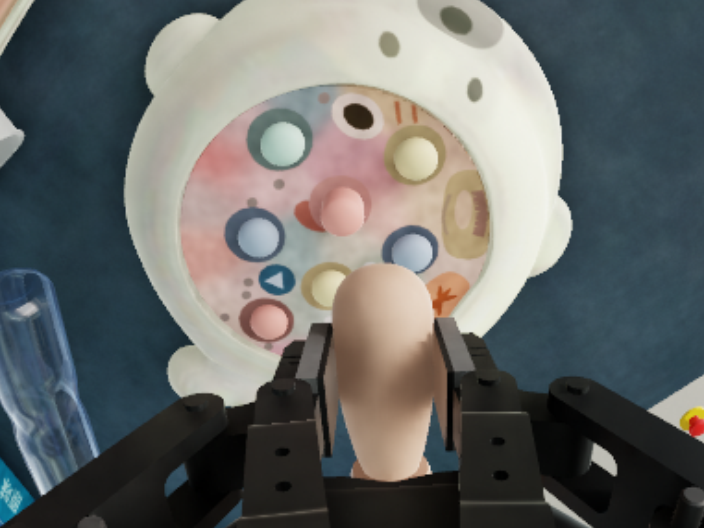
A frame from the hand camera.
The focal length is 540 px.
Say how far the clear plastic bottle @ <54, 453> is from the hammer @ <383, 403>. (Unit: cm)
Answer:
~27.2 centimeters
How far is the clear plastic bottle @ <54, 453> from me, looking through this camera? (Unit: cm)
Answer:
~30.2 centimeters
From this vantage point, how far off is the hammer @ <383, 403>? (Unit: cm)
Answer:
~14.1 centimeters
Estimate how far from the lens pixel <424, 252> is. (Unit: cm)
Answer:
~23.2 centimeters
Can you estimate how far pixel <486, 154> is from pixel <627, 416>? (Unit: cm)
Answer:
~14.5 centimeters
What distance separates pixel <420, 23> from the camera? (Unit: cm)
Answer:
~20.4 centimeters
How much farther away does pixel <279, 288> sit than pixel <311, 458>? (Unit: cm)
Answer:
~16.6 centimeters
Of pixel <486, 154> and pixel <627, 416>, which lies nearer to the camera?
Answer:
pixel <627, 416>
